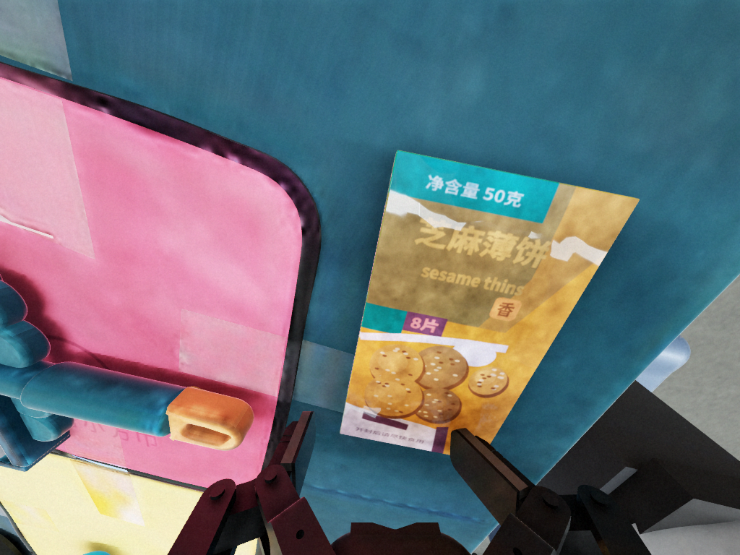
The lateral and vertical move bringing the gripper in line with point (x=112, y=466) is 0.239 metres left and 0.084 metres down.
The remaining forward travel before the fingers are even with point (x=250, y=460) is 0.033 metres.
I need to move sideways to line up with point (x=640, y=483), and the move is 0.186 metres right.
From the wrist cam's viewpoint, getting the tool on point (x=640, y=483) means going down.
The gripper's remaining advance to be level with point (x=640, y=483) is 0.011 metres.
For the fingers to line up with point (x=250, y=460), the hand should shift 0.107 metres left.
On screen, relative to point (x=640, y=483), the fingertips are higher.
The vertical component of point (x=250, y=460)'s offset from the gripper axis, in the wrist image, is 0.064 metres down.
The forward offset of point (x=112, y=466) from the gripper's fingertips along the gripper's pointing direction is 0.048 metres.
